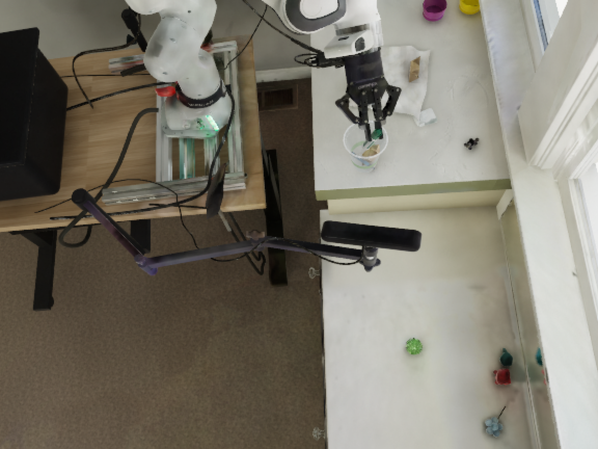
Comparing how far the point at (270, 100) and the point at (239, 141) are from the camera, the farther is the point at (270, 100).
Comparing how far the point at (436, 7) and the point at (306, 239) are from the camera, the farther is the point at (306, 239).
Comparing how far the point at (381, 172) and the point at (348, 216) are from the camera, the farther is the point at (348, 216).
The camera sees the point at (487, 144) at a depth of 130 centimeters.
